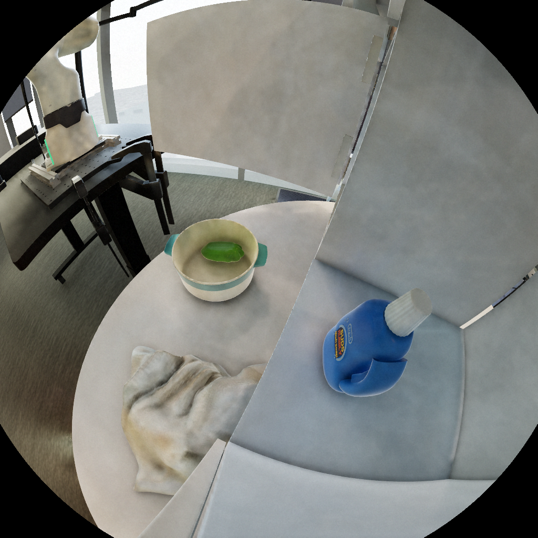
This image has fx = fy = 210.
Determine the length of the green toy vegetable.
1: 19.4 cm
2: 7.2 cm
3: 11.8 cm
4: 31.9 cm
2
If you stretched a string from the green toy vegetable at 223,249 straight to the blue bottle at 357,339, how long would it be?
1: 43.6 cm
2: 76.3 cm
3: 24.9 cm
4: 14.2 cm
3
